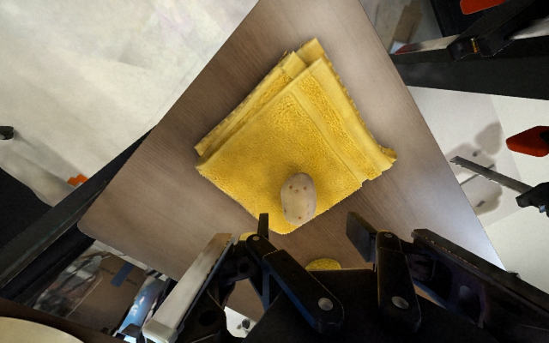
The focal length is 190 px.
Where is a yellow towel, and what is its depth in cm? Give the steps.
Position in the image: (287, 112)
Endpoints: (222, 190), (352, 99)
Size in pixels = √((352 - 222)² + (190 - 99)²) = 159 px
Physical size ≈ 17.0 cm
Depth = focal length · physical size / size in pixels = 190 · 17.0 / 159 = 20.3 cm
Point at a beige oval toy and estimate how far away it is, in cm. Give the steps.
Position in the image: (300, 196)
Endpoints: (295, 173), (302, 224)
Size in pixels = √((302 - 295)² + (224 - 173)²) = 51 px
Physical size ≈ 5.6 cm
Depth = focal length · physical size / size in pixels = 190 · 5.6 / 51 = 20.9 cm
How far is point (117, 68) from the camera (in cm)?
81.1
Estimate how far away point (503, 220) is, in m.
1.246
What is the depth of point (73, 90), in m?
0.846
